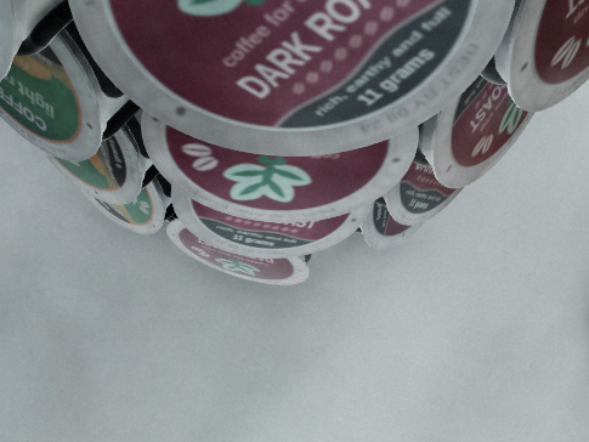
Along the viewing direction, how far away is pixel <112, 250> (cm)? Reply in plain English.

Pixel <112, 250> sits about 34.5 centimetres away.

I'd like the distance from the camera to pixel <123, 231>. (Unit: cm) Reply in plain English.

The depth is 34.6 centimetres.

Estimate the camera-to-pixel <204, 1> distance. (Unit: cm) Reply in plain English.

About 9.0 centimetres.

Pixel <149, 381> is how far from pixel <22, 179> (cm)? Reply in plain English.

approx 10.4 centimetres

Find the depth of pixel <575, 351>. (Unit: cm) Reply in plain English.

Pixel <575, 351> sits about 34.7 centimetres away.

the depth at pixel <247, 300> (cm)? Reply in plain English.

About 34.4 centimetres from the camera.

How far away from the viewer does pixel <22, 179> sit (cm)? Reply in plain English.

34.8 centimetres from the camera.

